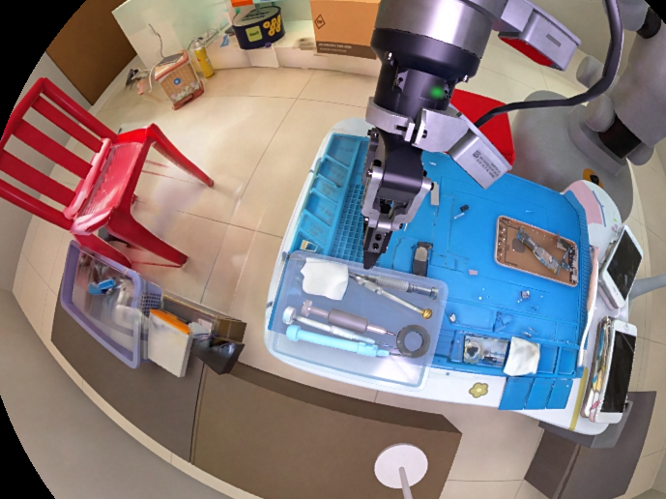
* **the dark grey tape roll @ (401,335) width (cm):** 3.8
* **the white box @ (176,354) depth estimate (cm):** 49.2
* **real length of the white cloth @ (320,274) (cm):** 5.7
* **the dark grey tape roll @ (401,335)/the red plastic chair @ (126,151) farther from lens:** red plastic chair
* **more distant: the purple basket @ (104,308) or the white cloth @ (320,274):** purple basket
